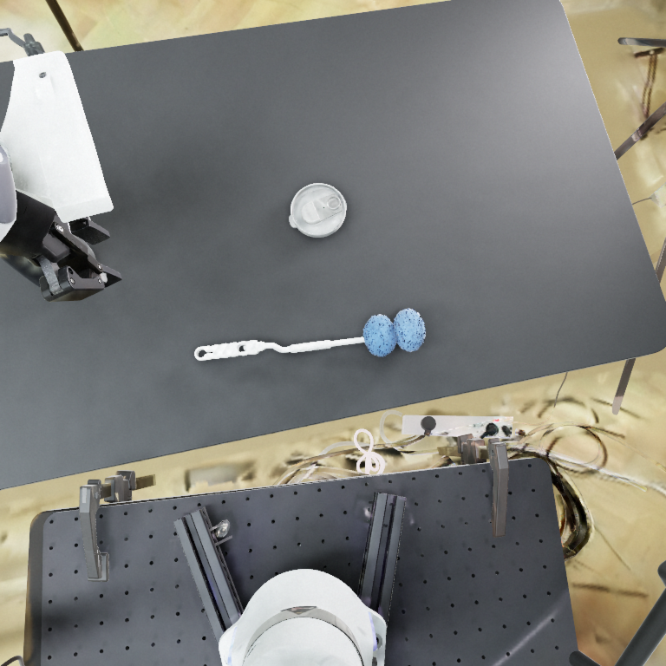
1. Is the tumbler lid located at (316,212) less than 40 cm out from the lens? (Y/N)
N
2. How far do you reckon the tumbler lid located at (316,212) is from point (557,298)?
~40.5 cm
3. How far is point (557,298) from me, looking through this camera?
~90.3 cm
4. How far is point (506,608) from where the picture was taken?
~69.5 cm
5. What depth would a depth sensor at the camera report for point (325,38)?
~98.8 cm
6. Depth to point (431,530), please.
~71.1 cm
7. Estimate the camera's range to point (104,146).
~92.0 cm
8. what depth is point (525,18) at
~102.0 cm
